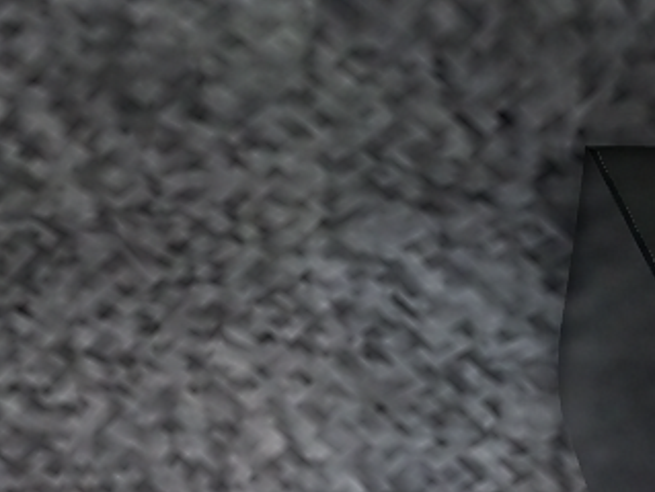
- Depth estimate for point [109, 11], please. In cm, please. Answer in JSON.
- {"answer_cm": 11.8}
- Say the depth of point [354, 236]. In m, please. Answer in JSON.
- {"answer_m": 0.129}
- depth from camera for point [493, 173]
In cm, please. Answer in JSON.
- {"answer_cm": 12.3}
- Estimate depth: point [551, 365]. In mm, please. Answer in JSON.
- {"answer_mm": 134}
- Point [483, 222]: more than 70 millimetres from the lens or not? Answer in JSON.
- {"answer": true}
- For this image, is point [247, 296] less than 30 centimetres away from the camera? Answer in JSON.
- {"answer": true}
